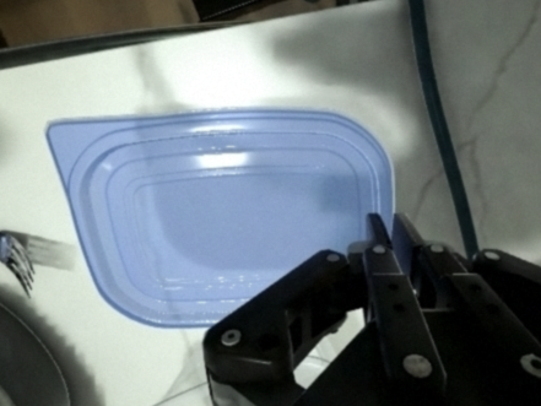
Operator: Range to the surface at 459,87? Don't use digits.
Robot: One hundred eighty-nine millimetres.
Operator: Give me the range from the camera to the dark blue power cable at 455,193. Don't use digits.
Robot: One hundred seventy-five millimetres.
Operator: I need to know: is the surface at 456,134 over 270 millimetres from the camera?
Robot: No.
